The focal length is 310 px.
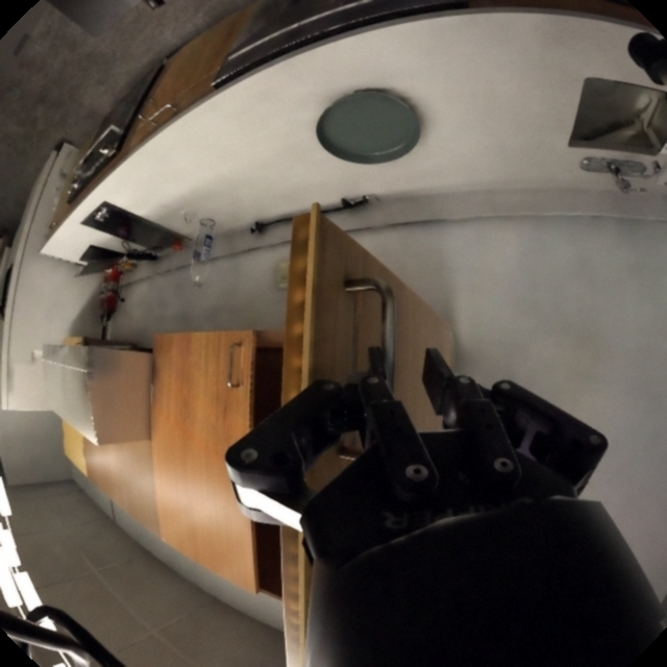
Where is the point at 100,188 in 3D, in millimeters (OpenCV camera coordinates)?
(-837, -523, 789)

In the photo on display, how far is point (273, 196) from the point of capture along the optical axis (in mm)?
981

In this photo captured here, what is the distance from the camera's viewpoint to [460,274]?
0.87 metres

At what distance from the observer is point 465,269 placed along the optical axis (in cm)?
86.0

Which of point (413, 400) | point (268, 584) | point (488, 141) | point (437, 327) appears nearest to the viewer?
point (413, 400)

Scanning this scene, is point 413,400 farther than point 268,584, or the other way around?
point 268,584

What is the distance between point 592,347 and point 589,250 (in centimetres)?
30.0

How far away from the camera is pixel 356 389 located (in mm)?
131

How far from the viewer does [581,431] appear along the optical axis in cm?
8.2

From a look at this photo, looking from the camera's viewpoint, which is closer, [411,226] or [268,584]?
[268,584]

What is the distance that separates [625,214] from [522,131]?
49.1cm

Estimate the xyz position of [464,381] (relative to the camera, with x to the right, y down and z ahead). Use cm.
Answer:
(5.6, 2.1, 12.2)

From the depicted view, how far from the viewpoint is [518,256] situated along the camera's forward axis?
0.79 m

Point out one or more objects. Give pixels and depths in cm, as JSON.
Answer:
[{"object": "dark green plate", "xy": [395, 124], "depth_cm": 60.7}, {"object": "cabinet door", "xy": [199, 364], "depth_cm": 79.1}, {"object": "water bottle", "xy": [204, 247], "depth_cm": 110.7}]

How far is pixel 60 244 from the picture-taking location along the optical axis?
1.18m

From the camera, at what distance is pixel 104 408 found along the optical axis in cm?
72.9

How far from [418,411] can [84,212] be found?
4.677 feet

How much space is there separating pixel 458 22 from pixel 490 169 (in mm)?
498
